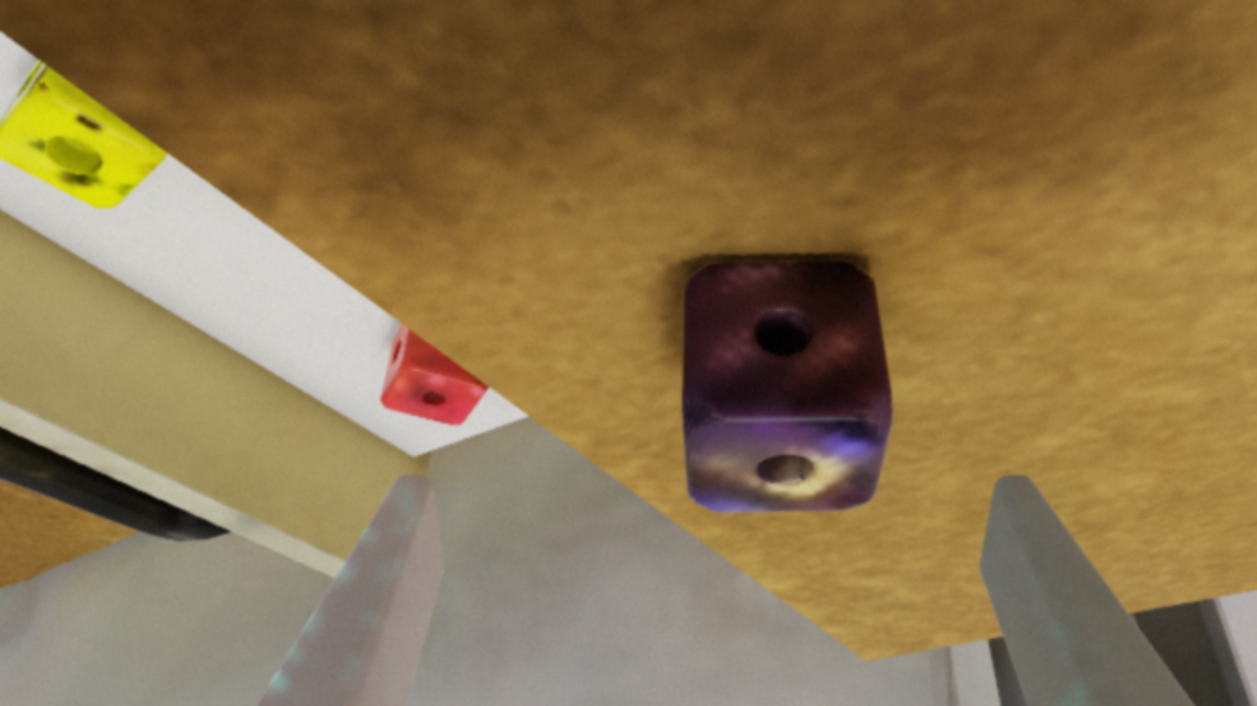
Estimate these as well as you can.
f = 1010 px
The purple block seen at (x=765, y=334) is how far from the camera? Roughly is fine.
0.19 metres

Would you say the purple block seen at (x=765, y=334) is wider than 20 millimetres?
Yes

